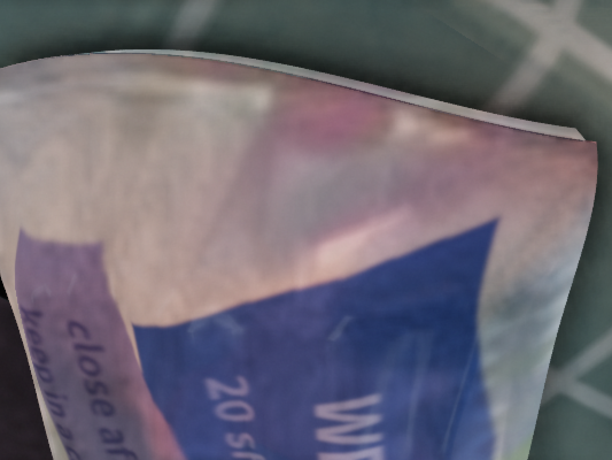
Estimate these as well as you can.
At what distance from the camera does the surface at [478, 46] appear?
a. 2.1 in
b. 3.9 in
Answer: b
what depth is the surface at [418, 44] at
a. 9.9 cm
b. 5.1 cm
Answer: a
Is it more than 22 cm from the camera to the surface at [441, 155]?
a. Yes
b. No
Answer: b
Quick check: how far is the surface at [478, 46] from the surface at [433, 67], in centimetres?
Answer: 0.6 cm
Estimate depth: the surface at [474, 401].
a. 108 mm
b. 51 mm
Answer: a
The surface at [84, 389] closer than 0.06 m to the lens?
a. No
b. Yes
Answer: a
